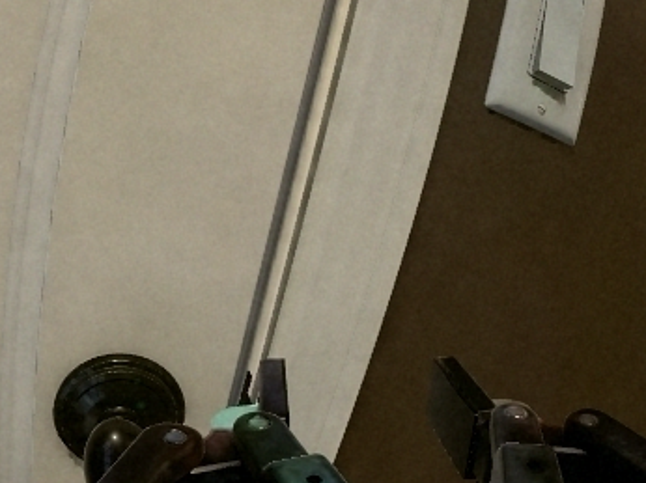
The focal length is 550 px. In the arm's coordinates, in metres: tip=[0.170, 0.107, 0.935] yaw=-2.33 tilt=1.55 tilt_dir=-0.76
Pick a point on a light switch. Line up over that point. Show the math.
Light switch: at (568, 8)
Where the gripper would land: below the picture
Gap right in the picture ≈ 0.106 m
Gap up in the picture ≈ 0.135 m
Picture right, in the arm's axes = (cos(yaw), sin(yaw)) = (cos(-2.33), sin(-2.33)) = (-0.688, -0.725)
Picture up, in the arm's axes = (-sin(yaw), cos(yaw)) = (0.725, -0.688)
Move = gap right × picture right + gap up × picture up = 0.106 × (-0.688, -0.725) + 0.135 × (0.725, -0.688) = (0.025, -0.170) m
Target = tip + move = (0.170, 0.107) + (0.025, -0.170) = (0.195, -0.063) m
Length of the move = √(0.025² + (-0.170)²) = 0.172 m
Lined up to begin with (within 0.02 m)? 0.172 ≥ 0.02, so no
